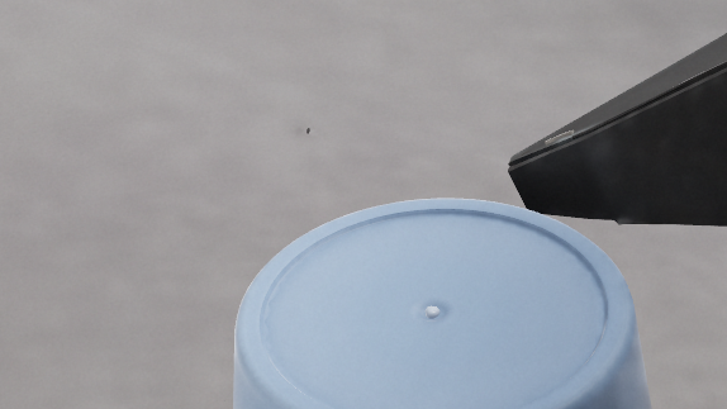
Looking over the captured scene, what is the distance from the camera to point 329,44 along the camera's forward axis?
620 mm

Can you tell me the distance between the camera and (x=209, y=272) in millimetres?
522

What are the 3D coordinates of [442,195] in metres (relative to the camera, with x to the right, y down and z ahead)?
(0.023, -0.003, 0.545)

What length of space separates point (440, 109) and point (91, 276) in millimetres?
127

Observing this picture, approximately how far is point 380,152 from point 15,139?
11.8 centimetres

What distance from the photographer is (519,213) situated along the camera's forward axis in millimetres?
283

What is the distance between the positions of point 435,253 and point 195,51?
1.172ft

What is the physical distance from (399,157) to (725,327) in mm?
121

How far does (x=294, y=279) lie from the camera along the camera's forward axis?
0.904 ft

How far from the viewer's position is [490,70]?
60.0cm

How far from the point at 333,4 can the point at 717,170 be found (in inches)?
14.18

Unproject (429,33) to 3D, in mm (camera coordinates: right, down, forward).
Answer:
(22, -57, 621)

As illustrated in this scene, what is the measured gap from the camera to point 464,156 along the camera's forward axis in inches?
22.07

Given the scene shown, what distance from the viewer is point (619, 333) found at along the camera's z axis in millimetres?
258

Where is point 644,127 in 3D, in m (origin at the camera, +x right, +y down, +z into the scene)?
(0.044, -0.012, 0.292)

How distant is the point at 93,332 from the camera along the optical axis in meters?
0.50

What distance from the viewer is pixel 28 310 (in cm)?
51.4
